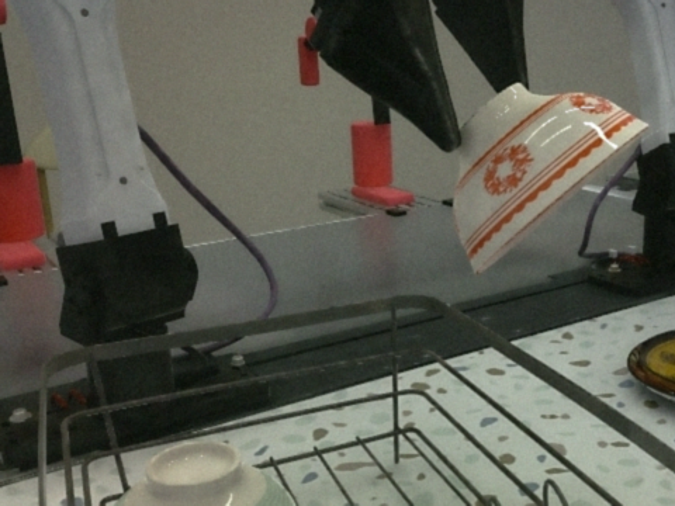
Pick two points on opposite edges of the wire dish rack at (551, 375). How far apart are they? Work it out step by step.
True size ≈ 13.0 cm
Opposite edges: (394, 296), (394, 487)
Apparent size = 487 - 296 = 191 px
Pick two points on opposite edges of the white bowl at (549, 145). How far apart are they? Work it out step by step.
True size ≈ 8.9 cm
Opposite edges: (452, 216), (592, 95)
Apparent size = sqrt((592 - 452)^2 + (216 - 95)^2) = 185 px
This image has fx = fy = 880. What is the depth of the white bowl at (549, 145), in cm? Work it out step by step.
Depth = focal length * true size / apparent size = 880 * 8.9 / 185 = 42.3 cm
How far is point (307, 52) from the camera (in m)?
1.618
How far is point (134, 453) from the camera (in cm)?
65.0
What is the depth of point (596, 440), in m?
0.648
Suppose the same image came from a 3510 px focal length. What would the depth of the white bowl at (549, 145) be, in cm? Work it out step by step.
Depth = focal length * true size / apparent size = 3510 * 8.9 / 185 = 168.9 cm
